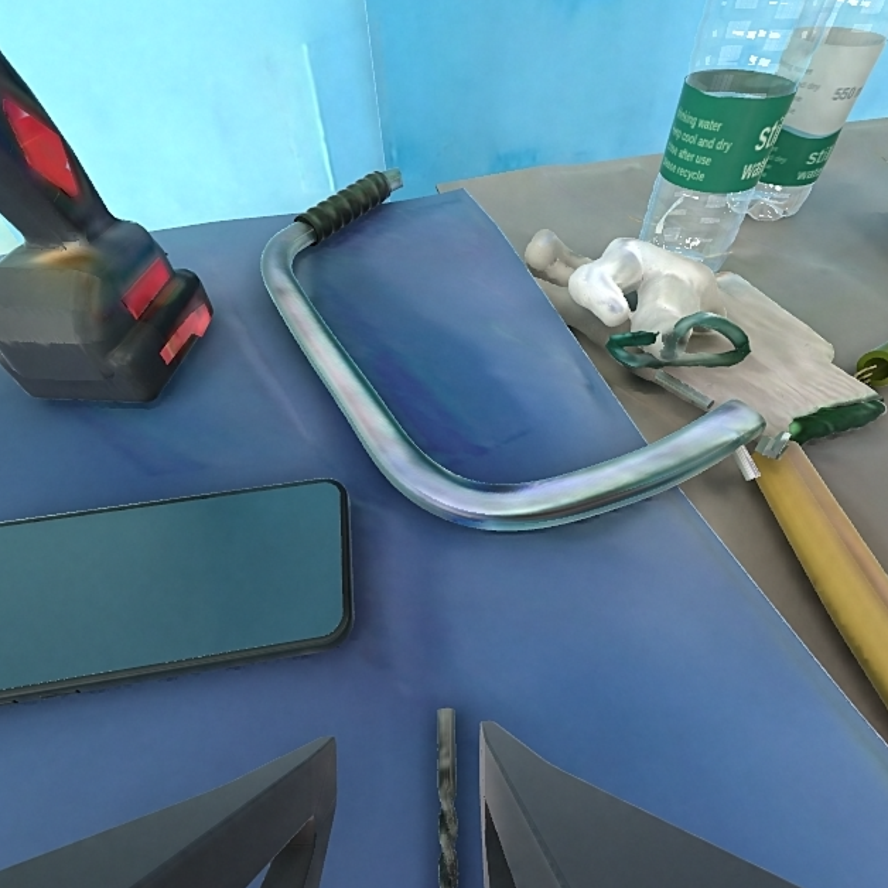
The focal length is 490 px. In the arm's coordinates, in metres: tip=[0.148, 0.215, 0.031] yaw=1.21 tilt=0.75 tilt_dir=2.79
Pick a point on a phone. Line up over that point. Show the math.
Phone: at (283, 559)
Spot straight below the gripper: (427, 797)
Offset right in the image: about -0.058 m
Offset up in the image: about 0.078 m
Image right, in the arm's axes = (cos(yaw), sin(yaw)) = (cos(1.21), sin(1.21)) = (0.353, 0.936)
Image up, in the arm's axes = (-sin(yaw), cos(yaw)) = (-0.936, 0.353)
Move = offset right * image right + offset up * image up = -0.058 * (0.353, 0.936) + 0.078 * (-0.936, 0.353) = (-0.093, -0.027) m
New position = tip + move = (0.148, 0.215) + (-0.093, -0.027) = (0.055, 0.188) m
Distance to move = sqrt((-0.093)^2 + (-0.027)^2) = 0.097 m
Lined up before moving (within 0.02 m)? 0.097 >= 0.02, so no
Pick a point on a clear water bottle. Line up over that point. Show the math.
Clear water bottle: at (757, 50)
Spot straight below the gripper: (427, 797)
Offset right in the image: about 0.163 m
Offset up in the image: about 0.306 m
Image right, in the arm's axes = (cos(yaw), sin(yaw)) = (cos(1.21), sin(1.21)) = (0.353, 0.936)
Image up, in the arm's axes = (-sin(yaw), cos(yaw)) = (-0.936, 0.353)
Move = offset right * image right + offset up * image up = 0.163 * (0.353, 0.936) + 0.306 * (-0.936, 0.353) = (-0.229, 0.261) m
New position = tip + move = (0.148, 0.215) + (-0.229, 0.261) = (-0.081, 0.476) m
Distance to move = sqrt((-0.229)^2 + 0.261^2) = 0.347 m
Lined up before moving (within 0.02 m)? 0.347 >= 0.02, so no
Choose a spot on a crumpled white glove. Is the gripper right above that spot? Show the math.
Crumpled white glove: at (673, 316)
Spot straight below the gripper: (427, 797)
Offset right in the image: about 0.121 m
Offset up in the image: about 0.205 m
Image right, in the arm's axes = (cos(yaw), sin(yaw)) = (cos(1.21), sin(1.21)) = (0.353, 0.936)
Image up, in the arm's axes = (-sin(yaw), cos(yaw)) = (-0.936, 0.353)
Move = offset right * image right + offset up * image up = 0.121 * (0.353, 0.936) + 0.205 * (-0.936, 0.353) = (-0.149, 0.186) m
New position = tip + move = (0.148, 0.215) + (-0.149, 0.186) = (-0.001, 0.401) m
Distance to move = sqrt((-0.149)^2 + 0.186^2) = 0.238 m
Lined up (within 0.02 m)? 0.238 >= 0.02, so no
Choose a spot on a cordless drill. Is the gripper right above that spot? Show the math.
Cordless drill: at (112, 296)
Spot straight below the gripper: (427, 797)
Offset right in the image: about -0.155 m
Offset up in the image: about 0.198 m
Image right, in the arm's axes = (cos(yaw), sin(yaw)) = (cos(1.21), sin(1.21)) = (0.353, 0.936)
Image up, in the arm's axes = (-sin(yaw), cos(yaw)) = (-0.936, 0.353)
Move = offset right * image right + offset up * image up = -0.155 * (0.353, 0.936) + 0.198 * (-0.936, 0.353) = (-0.240, -0.075) m
New position = tip + move = (0.148, 0.215) + (-0.240, -0.075) = (-0.092, 0.140) m
Distance to move = sqrt((-0.240)^2 + (-0.075)^2) = 0.251 m
Lined up (within 0.02 m)? 0.251 >= 0.02, so no
